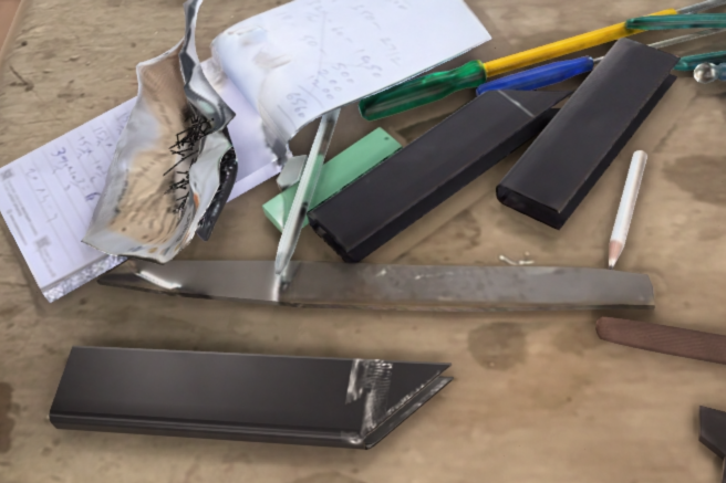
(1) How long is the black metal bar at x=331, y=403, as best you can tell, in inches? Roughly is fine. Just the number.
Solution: 7
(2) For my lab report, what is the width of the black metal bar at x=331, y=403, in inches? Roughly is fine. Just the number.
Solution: 2
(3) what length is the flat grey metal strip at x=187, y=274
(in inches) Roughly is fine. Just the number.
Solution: 12
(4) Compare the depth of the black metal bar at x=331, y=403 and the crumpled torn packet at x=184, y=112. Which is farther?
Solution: crumpled torn packet
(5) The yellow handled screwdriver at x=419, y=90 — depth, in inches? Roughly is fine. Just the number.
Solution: 21
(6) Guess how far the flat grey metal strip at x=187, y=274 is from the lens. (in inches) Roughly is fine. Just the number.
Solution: 20
